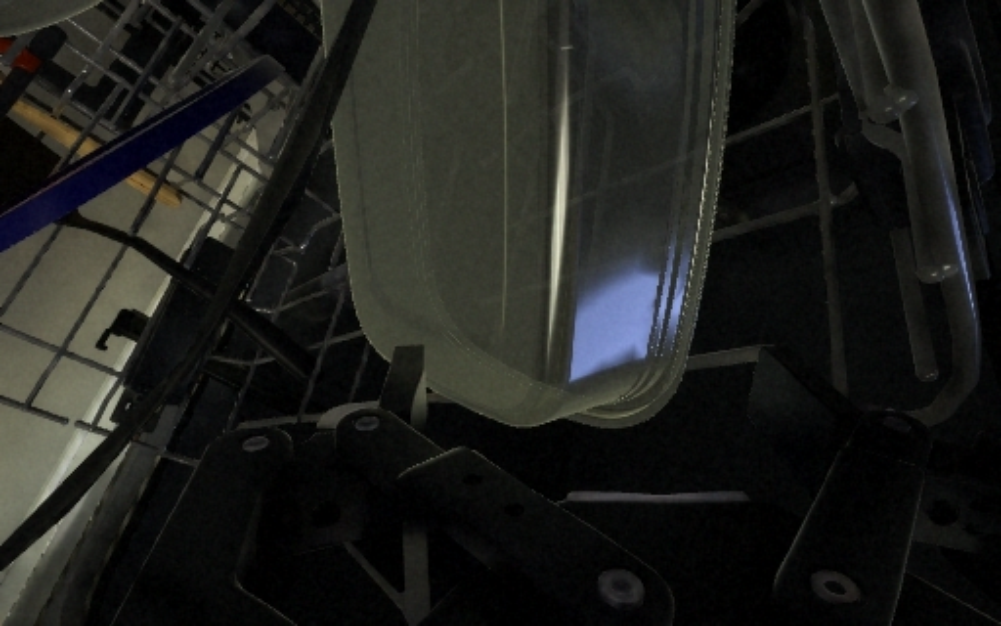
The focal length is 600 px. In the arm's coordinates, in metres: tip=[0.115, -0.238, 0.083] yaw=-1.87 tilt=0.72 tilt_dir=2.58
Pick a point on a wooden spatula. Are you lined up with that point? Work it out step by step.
Wooden spatula: at (53, 130)
Spot straight below the gripper: (590, 299)
Error right in the image ~ -0.365 m
Error up in the image ~ -0.150 m (measured in the arm's xy plane; from this camera angle, the point appears above the landing spot)
Image right, in the arm's axes = (cos(yaw), sin(yaw)) = (cos(-1.87), sin(-1.87)) = (-0.295, -0.956)
Image up, in the arm's axes = (-sin(yaw), cos(yaw)) = (0.956, -0.295)
Move = error right * image right + error up * image up = -0.365 * (-0.295, -0.956) + (-0.150) * (0.956, -0.295) = (-0.036, 0.393) m
Target = tip + move = (0.115, -0.238) + (-0.036, 0.393) = (0.079, 0.155) m
Length of the move = sqrt((-0.036)**2 + 0.393**2) = 0.395 m
Lined up (within 0.02 m)? 0.395 >= 0.02, so no
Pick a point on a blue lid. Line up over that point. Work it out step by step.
Blue lid: at (42, 206)
Spot straight below the gripper: (590, 299)
Error right in the image ~ -0.177 m
Error up in the image ~ -0.002 m
Image right, in the arm's axes = (cos(yaw), sin(yaw)) = (cos(-1.87), sin(-1.87)) = (-0.295, -0.956)
Image up, in the arm's axes = (-sin(yaw), cos(yaw)) = (0.956, -0.295)
Move = error right * image right + error up * image up = -0.177 * (-0.295, -0.956) + (-0.002) * (0.956, -0.295) = (0.050, 0.170) m
Target = tip + move = (0.115, -0.238) + (0.050, 0.170) = (0.165, -0.068) m
Length of the move = sqrt(0.050**2 + 0.170**2) = 0.177 m
Lined up before the move (within 0.02 m)? 0.177 >= 0.02, so no
